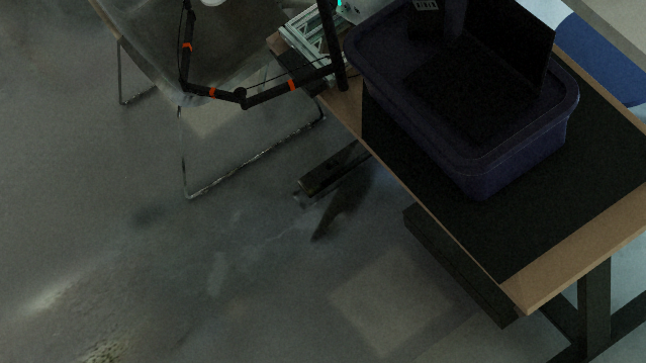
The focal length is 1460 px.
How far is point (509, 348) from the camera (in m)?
4.526
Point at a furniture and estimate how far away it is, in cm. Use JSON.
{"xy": [144, 39], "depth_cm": 482.3}
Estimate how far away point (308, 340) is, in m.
4.681
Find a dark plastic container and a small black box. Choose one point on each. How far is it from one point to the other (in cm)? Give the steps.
Dark plastic container: pixel (378, 54), depth: about 398.0 cm
Small black box: pixel (424, 28), depth: about 394.0 cm
Offset in the image plane: about 13.4 cm
Depth offset = 398.0 - 394.0 = 4.0 cm
Distance = sqrt(offset in the image plane^2 + depth offset^2) = sqrt(13.4^2 + 4.0^2) = 14.0 cm
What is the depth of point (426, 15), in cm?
396.1
